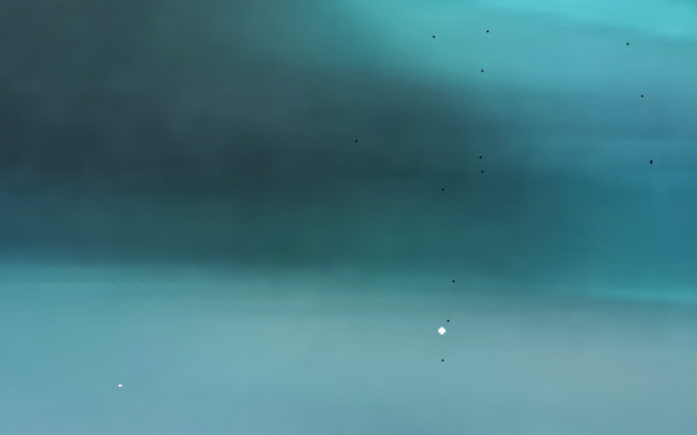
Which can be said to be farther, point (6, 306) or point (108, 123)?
point (108, 123)

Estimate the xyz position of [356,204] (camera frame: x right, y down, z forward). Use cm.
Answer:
(0.3, -0.5, 29.8)

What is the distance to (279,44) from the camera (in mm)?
347

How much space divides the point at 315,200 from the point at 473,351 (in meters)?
0.086

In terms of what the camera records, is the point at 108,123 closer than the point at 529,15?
Yes

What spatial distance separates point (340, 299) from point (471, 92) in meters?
0.113

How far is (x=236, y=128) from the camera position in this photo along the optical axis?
321 mm

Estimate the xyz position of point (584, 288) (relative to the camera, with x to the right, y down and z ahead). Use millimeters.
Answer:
(86, 26, 275)

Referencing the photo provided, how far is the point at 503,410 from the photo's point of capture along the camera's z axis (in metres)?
0.251

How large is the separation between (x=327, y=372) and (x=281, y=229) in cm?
6.2

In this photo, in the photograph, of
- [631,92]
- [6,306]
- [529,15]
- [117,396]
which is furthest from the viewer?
[529,15]

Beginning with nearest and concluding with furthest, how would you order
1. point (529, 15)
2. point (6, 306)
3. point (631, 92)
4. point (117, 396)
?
point (117, 396) → point (6, 306) → point (631, 92) → point (529, 15)

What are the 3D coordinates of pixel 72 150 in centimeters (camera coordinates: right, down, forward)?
(-11.7, -2.8, 31.8)

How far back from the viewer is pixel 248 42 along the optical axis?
348 millimetres

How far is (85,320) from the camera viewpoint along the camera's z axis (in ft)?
0.902

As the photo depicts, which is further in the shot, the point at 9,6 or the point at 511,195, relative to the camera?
the point at 9,6

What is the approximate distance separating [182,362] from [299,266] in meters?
0.055

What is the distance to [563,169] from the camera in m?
0.303

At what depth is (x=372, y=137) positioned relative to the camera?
12.43 inches

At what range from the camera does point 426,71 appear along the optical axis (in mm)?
335

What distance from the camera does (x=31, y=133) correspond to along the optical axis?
0.324 metres

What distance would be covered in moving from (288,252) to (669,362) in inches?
5.55

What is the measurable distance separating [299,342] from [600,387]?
0.105 meters
